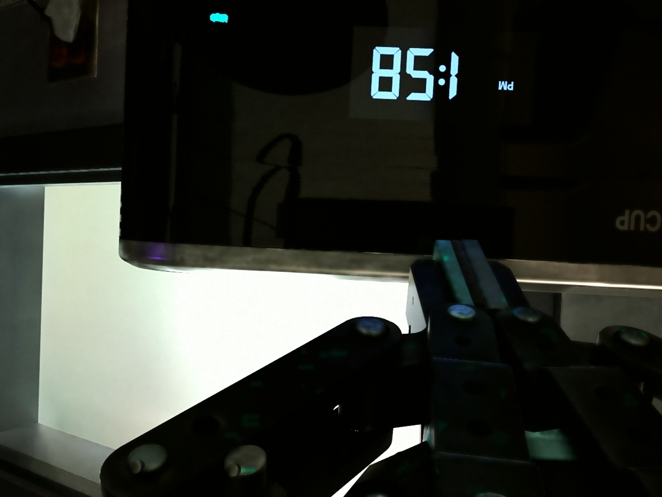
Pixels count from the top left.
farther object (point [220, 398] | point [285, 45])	point [285, 45]
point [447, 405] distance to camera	9.0 centimetres
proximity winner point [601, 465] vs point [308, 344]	point [601, 465]
